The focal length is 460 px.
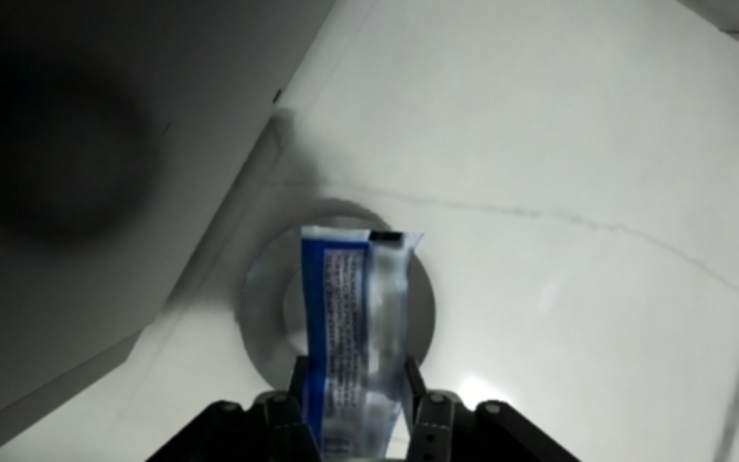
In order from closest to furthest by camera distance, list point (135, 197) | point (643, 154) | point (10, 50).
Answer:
point (10, 50) → point (135, 197) → point (643, 154)

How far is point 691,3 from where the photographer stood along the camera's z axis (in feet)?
1.14

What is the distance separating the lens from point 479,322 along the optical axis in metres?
0.34

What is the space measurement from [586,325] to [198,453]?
30.4cm

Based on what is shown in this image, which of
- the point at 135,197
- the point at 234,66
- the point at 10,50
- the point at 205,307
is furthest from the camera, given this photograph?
the point at 205,307

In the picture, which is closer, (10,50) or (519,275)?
(10,50)

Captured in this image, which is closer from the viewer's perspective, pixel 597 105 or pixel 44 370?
pixel 44 370

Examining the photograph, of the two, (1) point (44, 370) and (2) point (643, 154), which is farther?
(2) point (643, 154)

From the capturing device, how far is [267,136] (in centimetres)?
33.2

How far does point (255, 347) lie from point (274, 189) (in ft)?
0.37

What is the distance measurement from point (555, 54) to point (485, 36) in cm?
5.3

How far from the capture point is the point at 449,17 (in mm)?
341

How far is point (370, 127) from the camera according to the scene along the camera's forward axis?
0.34m

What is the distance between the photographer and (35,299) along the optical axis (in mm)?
146

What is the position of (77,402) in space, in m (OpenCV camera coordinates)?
(-0.215, 0.126, 0.324)

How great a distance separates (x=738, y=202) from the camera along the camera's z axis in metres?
0.36

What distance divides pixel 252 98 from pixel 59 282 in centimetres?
14.2

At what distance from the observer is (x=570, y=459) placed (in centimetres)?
13.5

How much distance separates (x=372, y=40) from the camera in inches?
13.26

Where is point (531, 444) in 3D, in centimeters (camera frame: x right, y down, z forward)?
(4.9, 6.5, 14.2)

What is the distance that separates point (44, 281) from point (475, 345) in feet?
0.92

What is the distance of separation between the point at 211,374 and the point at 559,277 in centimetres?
26.8

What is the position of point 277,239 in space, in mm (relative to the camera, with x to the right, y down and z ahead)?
(-62, 6, 306)
